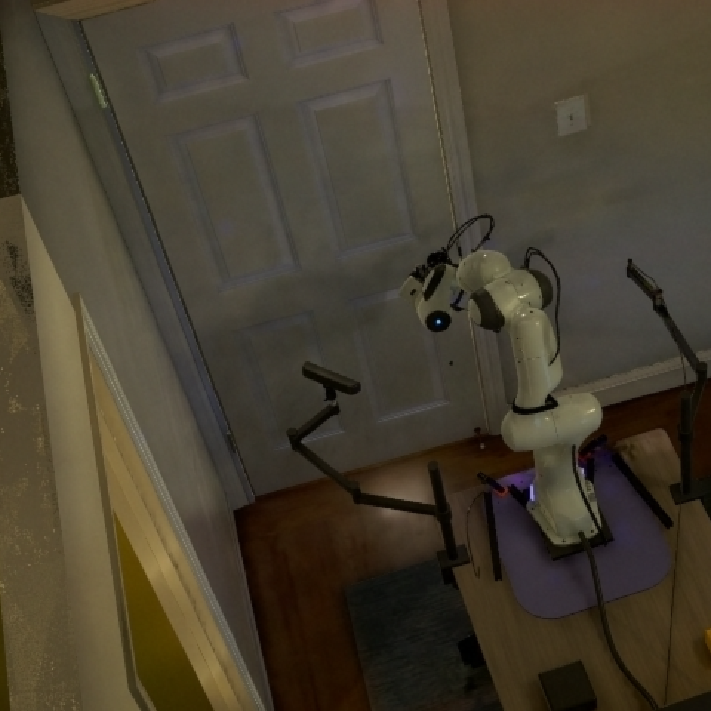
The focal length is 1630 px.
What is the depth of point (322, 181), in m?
4.453
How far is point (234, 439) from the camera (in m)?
5.177
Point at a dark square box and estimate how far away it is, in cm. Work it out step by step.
Position in the image: (560, 696)
Edge pixels: (545, 698), (590, 682)
Apparent size = sqrt((590 - 545)**2 + (698 - 682)**2) = 48 px
True size ~ 11.7 cm
Depth = focal length * true size / apparent size = 1630 * 11.7 / 48 = 397.3 cm
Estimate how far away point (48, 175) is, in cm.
332.5
